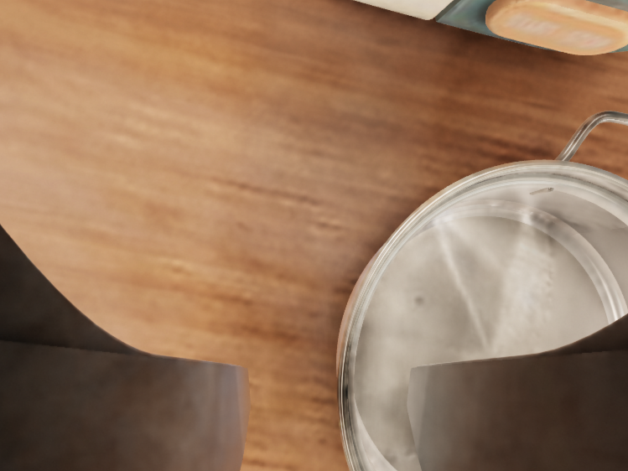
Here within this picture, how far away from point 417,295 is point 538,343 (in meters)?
0.040

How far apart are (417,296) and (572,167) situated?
5.1 centimetres

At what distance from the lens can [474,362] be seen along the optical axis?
0.071 metres

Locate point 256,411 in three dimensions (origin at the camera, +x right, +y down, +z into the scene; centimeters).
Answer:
(-1.5, 4.6, 13.3)

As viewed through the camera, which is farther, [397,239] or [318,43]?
[318,43]

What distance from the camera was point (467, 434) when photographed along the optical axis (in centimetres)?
7.5

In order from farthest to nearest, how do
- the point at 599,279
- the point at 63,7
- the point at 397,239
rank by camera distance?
1. the point at 599,279
2. the point at 63,7
3. the point at 397,239

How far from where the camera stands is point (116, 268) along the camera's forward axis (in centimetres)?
12.9

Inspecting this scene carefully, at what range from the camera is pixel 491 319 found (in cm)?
14.5

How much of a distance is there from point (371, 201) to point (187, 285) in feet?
0.179

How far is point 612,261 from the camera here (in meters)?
0.145

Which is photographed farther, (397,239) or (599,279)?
(599,279)

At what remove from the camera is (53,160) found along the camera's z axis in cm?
12.7

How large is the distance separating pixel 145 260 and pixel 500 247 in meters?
0.098

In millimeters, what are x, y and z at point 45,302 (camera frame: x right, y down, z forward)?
(-18, 5, 35)

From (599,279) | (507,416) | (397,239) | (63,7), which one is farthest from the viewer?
(599,279)

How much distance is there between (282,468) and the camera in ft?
0.439

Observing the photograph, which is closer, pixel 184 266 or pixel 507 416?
pixel 507 416

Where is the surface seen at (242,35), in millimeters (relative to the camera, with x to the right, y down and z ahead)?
(-19, -54, 137)

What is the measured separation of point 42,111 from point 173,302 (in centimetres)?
5.8

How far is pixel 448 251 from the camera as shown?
143 mm

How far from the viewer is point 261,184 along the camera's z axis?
13.6 centimetres

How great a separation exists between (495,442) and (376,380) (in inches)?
2.92
